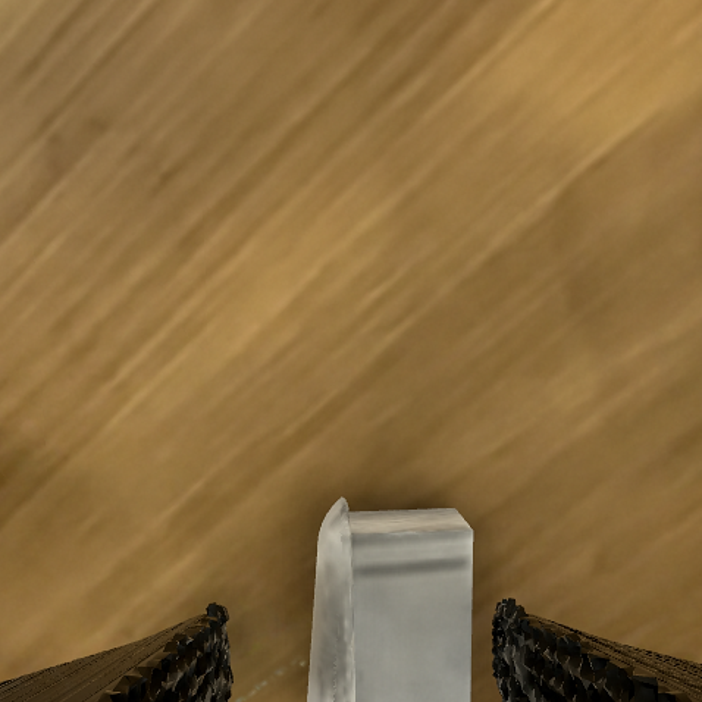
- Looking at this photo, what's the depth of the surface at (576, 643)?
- Roughly 9.3 cm from the viewpoint.
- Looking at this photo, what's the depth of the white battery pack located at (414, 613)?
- Roughly 12.7 cm from the viewpoint.
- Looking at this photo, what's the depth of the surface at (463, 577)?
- Roughly 12.7 cm from the viewpoint.
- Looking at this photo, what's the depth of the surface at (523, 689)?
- Roughly 11.1 cm from the viewpoint.
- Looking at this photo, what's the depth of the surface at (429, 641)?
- Roughly 12.8 cm from the viewpoint.
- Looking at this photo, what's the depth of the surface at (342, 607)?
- Roughly 12.2 cm from the viewpoint.
